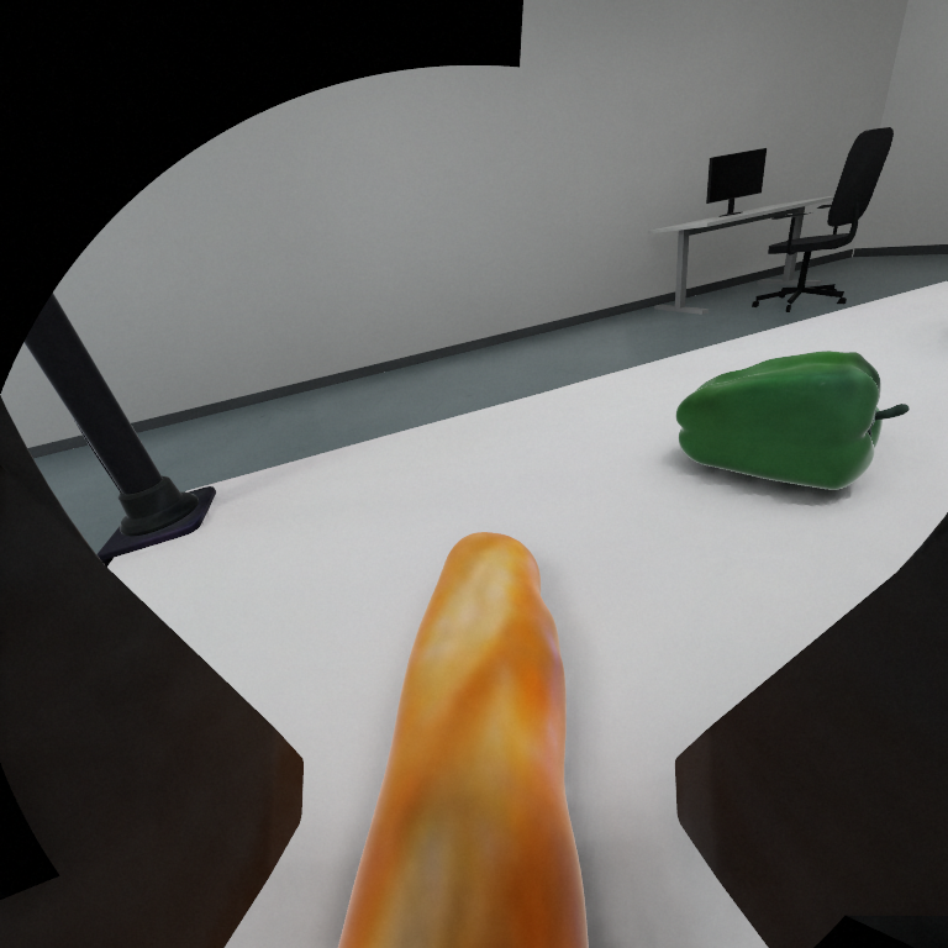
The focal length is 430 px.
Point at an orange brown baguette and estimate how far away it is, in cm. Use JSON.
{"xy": [453, 823], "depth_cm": 9.6}
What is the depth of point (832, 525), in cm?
21.1
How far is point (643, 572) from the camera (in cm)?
20.5
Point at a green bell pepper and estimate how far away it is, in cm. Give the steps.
Pixel: (753, 427)
Edge pixels: (780, 481), (802, 354)
Span in the image = √((802 - 780)² + (481 - 354)²) = 129 px
Real span ≈ 7.2 cm
Distance = focal length · real span / span in the image = 430 · 7.2 / 129 = 24.0 cm
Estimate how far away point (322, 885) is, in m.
0.121
